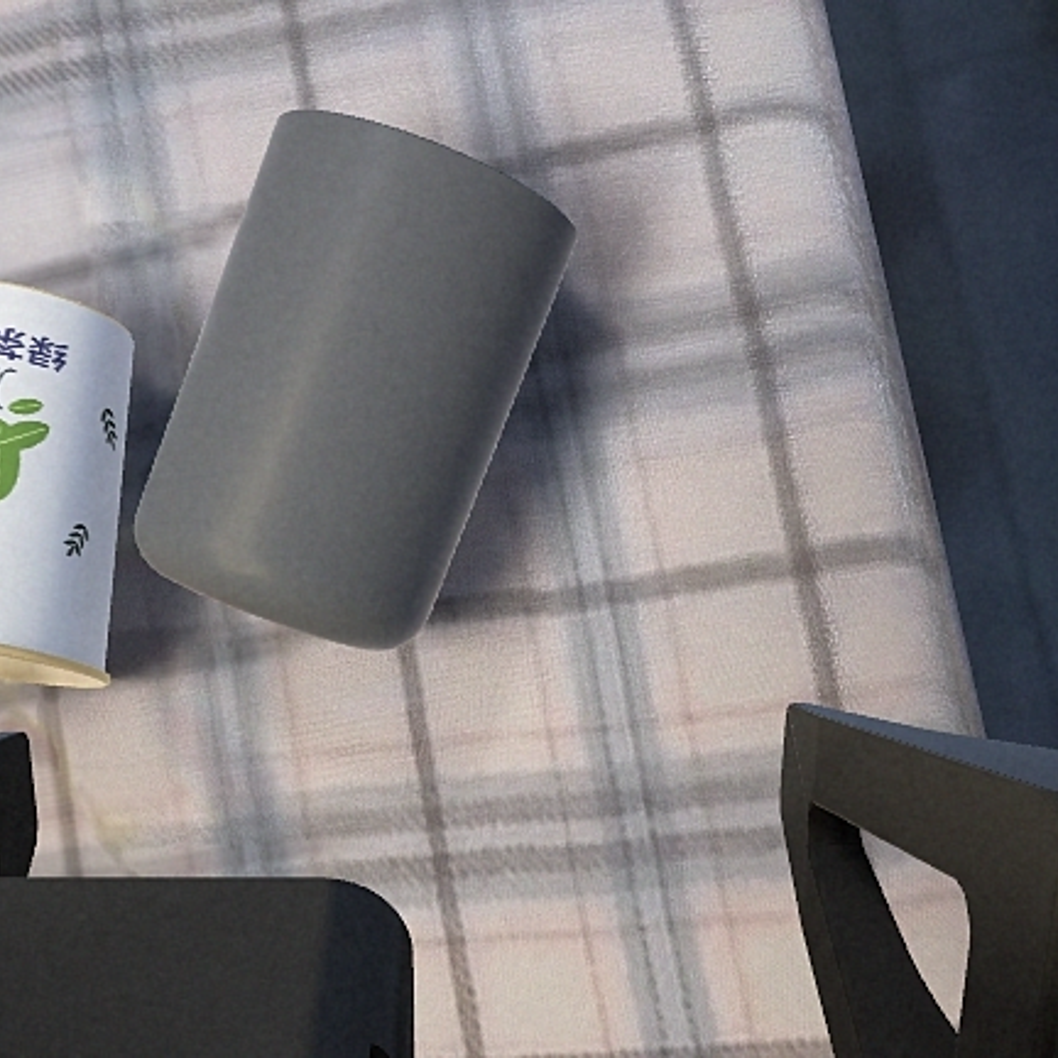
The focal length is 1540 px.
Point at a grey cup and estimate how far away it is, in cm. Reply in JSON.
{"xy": [437, 277], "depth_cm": 31.5}
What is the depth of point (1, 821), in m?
0.170
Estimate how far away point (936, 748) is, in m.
0.132
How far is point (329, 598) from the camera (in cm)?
31.5
